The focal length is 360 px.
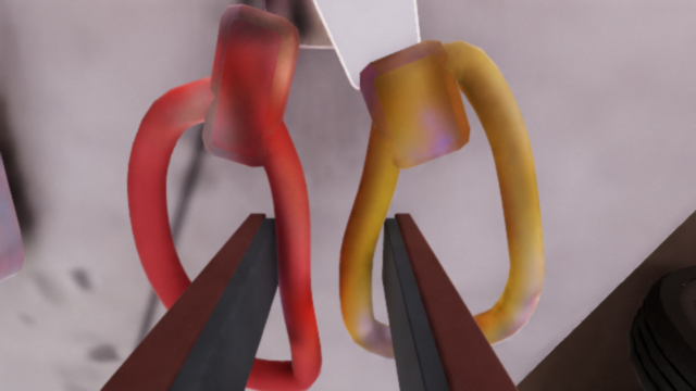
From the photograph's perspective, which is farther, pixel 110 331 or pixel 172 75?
pixel 110 331

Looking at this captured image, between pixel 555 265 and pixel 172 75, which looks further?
pixel 555 265

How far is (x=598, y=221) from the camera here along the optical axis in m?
0.159

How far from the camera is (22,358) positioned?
20.6 cm

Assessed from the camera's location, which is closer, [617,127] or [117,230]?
[617,127]

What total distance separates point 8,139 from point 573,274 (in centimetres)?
25.8

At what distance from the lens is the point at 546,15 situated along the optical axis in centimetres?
12.4

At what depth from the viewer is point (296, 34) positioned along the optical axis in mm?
77

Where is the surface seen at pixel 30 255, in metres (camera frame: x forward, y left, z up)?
(0.174, 0.154, -0.029)

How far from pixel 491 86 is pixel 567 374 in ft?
1.102

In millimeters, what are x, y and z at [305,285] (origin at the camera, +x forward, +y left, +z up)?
(97, 12, -24)

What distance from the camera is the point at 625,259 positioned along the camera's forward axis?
16.8 cm

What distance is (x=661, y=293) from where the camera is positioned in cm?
21.0

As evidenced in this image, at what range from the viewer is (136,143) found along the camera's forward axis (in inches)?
3.30

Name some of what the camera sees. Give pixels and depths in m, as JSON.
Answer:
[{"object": "scissors", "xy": [430, 73], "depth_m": 0.077}]

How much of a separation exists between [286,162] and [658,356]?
0.228 meters

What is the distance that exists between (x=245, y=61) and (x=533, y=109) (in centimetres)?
11.2

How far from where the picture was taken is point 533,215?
8.9cm
